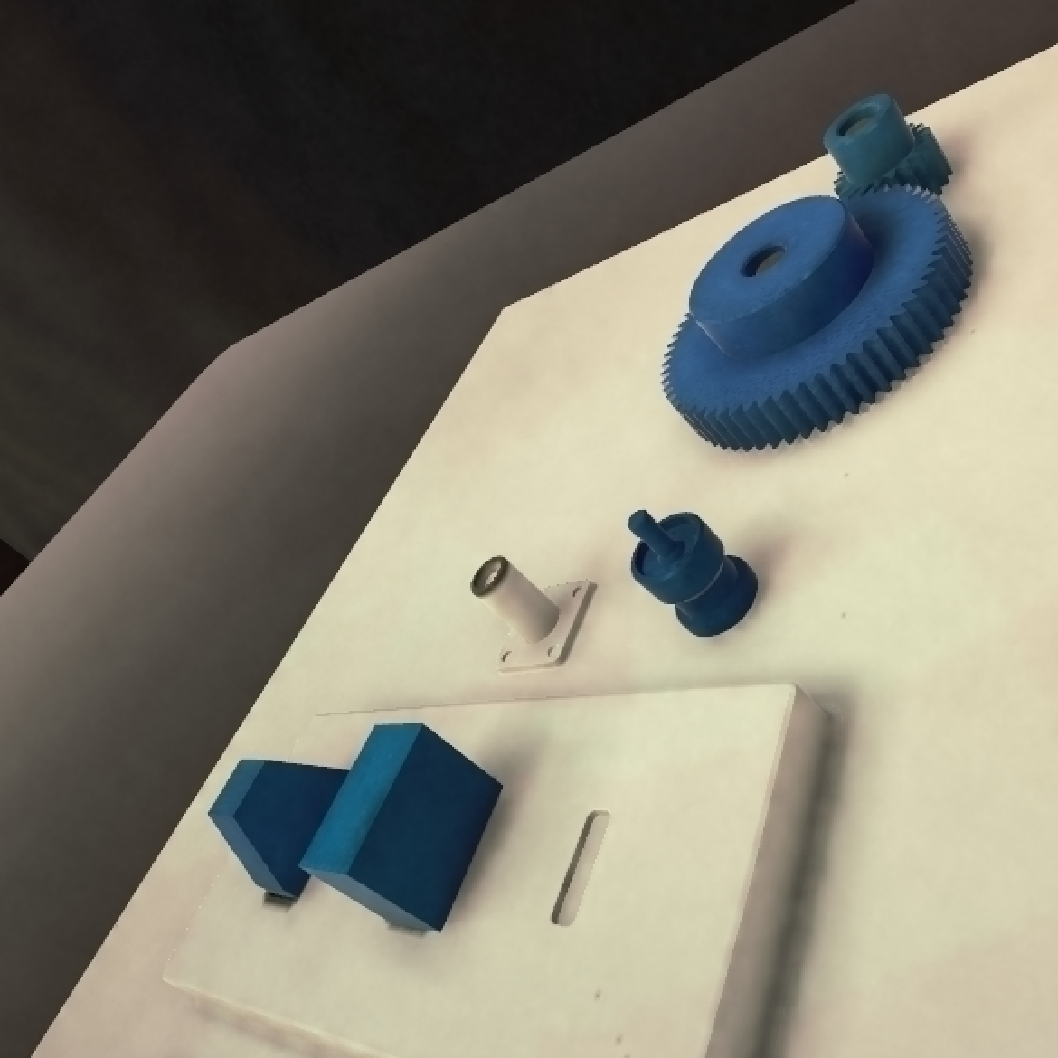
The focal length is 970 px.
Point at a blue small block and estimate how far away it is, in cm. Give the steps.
Position in the image: (429, 836)
Endpoints: (340, 787), (471, 857)
Apparent size = √((471 - 340)² + (857 - 787)²) = 149 px
Real size ≈ 2.1 cm
Depth = focal length × real size / apparent size = 970 × 2.1 / 149 = 13.7 cm
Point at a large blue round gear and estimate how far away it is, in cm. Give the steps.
Position in the image: (867, 272)
Endpoints: (669, 402), (954, 223)
Apparent size = √((954 - 669)² + (402 - 223)²) = 337 px
Real size ≈ 6.0 cm
Depth = focal length × real size / apparent size = 970 × 6.0 / 337 = 17.3 cm
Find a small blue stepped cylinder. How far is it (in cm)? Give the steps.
Position in the image: (709, 577)
Endpoints: (631, 514), (741, 620)
Apparent size = √((741 - 631)² + (620 - 514)²) = 153 px
Real size ≈ 2.3 cm
Depth = focal length × real size / apparent size = 970 × 2.3 / 153 = 14.6 cm
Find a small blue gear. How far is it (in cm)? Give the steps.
Position in the image: (910, 161)
Endpoints: (826, 147), (938, 143)
Apparent size = √((938 - 826)² + (147 - 143)²) = 112 px
Real size ≈ 2.2 cm
Depth = focal length × real size / apparent size = 970 × 2.2 / 112 = 19.1 cm
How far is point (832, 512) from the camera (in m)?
0.150
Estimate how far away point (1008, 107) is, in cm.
20.2
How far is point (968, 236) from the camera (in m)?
0.179
